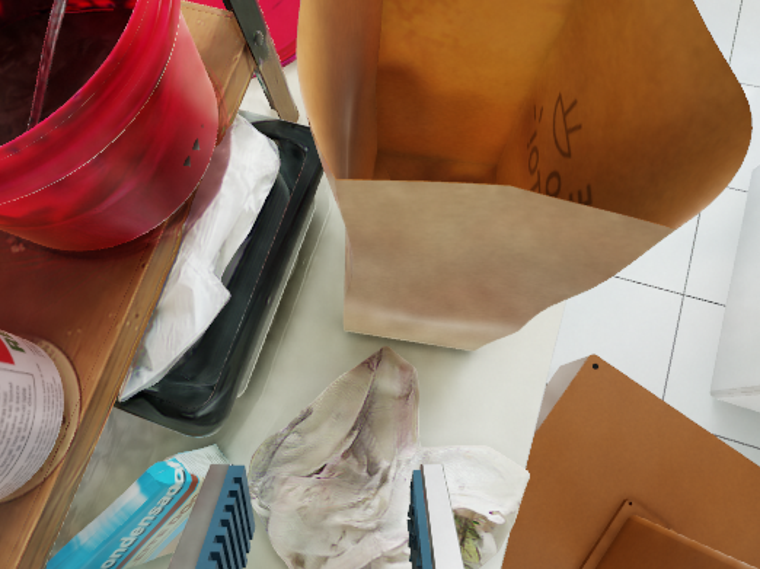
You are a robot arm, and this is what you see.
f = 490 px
- How far across, left or right, is the long metal utensil at column 56, row 19 from the jaws? Tell me briefly.
- Maybe 6 in left.
- What is the separation between the fingertips and the brown paper bag at column 460, row 166? Tell me briefly.
- It's 16 in.
- Lining up with the spot at pixel column 79, row 106 — what's the left/right and up/down move for the gripper? Tell me briefly.
- Move 4 in left and 3 in up.
- Should the end effector go left or right so it's aligned with the spot at pixel column 457, row 284? Tell me briefly.
- From what I can see, right.
- Along the gripper's forward direction, how far do the fingertips have left to the long metal utensil at column 56, row 19? Tell me briefly.
- Roughly 8 in.
- how far till the fingertips are even with the spot at pixel column 79, row 106
Tell me briefly.
- Roughly 5 in.
